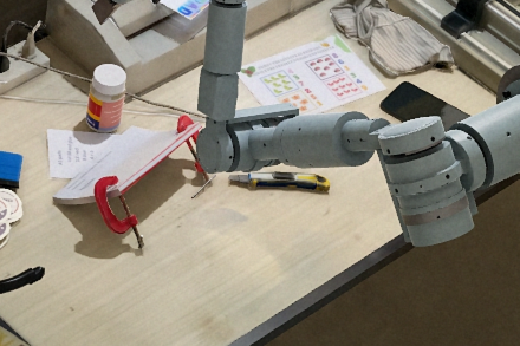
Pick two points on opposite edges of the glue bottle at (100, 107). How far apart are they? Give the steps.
Actual size ~ 5.7 cm
Edges: (87, 106), (122, 111)
Size in the image = sqrt((122 - 87)**2 + (111 - 106)**2) = 35 px
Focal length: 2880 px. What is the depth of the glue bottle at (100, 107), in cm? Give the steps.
Distance = focal length * actual size / size in the image = 2880 * 5.7 / 35 = 469.0 cm
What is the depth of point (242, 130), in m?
4.008
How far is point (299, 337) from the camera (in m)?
5.339
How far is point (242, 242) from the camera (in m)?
4.503
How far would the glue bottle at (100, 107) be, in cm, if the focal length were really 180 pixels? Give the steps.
Distance = focal length * actual size / size in the image = 180 * 5.7 / 35 = 29.3 cm
